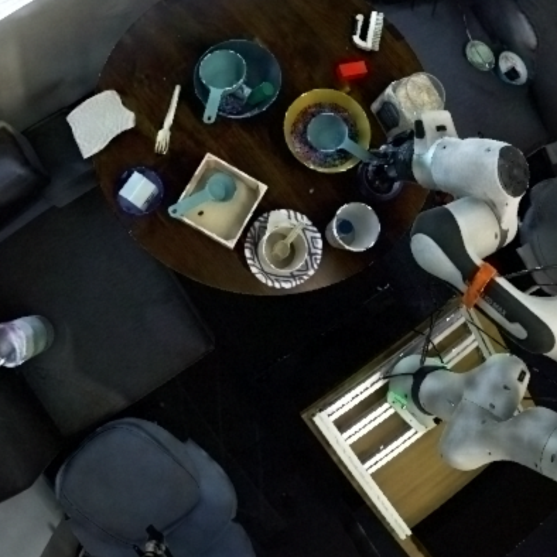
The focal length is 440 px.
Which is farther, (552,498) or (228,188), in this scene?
(552,498)

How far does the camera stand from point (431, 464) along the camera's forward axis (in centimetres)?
117.5

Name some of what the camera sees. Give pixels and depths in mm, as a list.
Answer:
- teal measuring cup [327, 139]: 864 mm
- flat off-white sheet [89, 118]: 824 mm
- cream cup [280, 233]: 875 mm

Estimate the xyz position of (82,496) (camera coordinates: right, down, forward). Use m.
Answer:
(-0.724, 0.789, 1.377)

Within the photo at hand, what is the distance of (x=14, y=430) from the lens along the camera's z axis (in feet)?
4.08

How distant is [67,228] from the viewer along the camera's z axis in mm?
1500

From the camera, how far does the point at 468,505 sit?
3.605 feet

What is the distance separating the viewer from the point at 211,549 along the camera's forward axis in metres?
1.38

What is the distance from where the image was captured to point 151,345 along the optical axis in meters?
1.54

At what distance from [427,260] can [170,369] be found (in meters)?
1.21

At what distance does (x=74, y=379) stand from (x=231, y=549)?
82.4 cm

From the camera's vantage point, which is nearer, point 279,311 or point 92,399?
point 92,399

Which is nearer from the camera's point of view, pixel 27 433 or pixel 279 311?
pixel 27 433

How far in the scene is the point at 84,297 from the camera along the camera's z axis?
151.0cm

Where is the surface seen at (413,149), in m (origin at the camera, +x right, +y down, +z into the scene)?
(0.212, -0.205, 0.658)

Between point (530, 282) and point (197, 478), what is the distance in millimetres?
1953

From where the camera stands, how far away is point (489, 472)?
116.6 cm

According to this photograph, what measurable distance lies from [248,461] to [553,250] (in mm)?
1665
